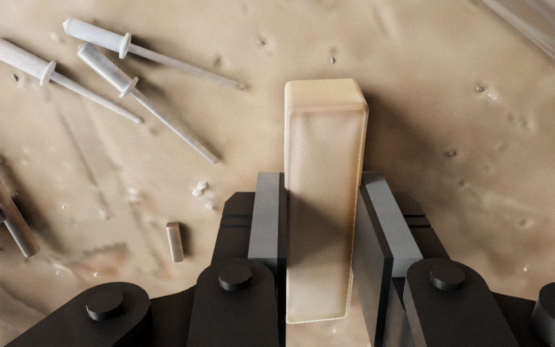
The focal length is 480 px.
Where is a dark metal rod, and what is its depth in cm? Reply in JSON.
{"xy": [15, 225], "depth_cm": 12.9}
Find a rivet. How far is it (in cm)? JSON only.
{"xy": [94, 33], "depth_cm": 10.8}
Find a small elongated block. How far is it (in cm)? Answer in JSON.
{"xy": [177, 246], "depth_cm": 13.6}
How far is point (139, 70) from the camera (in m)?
0.116
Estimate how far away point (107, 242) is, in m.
0.139
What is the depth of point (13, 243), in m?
0.139
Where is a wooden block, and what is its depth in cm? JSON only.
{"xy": [330, 134], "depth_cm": 9.8}
